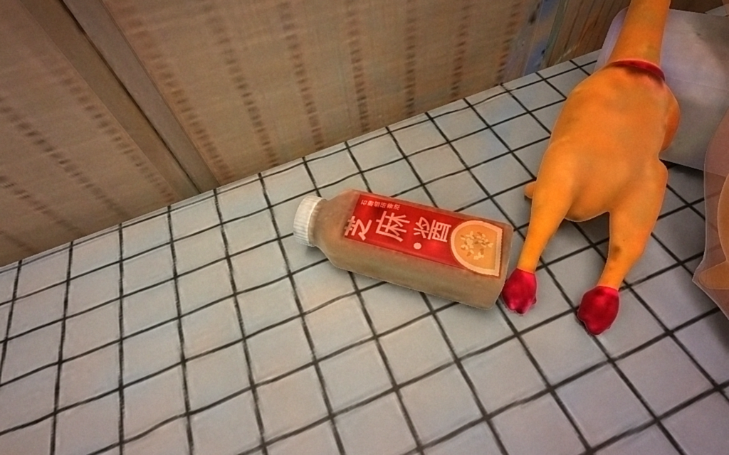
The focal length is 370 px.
* **which farther the orange rubber chicken near <620, 128> vs the spot at <471, 126>:** spot at <471, 126>
* **camera depth of the spot at <641, 450> (cm):** 22
* **distance camera to the brown bottle near <379, 232> (cm):** 26
* **the spot at <236, 220> z-depth (cm):** 35
* **range to the spot at <342, 357> (cm):** 27
* **camera depth of the spot at <274, 397> (cm):** 26
* **camera range to the spot at <608, 47> (cm):** 30
* **distance the brown bottle near <379, 232> to the orange rubber chicken near <620, 128> (cm):** 17
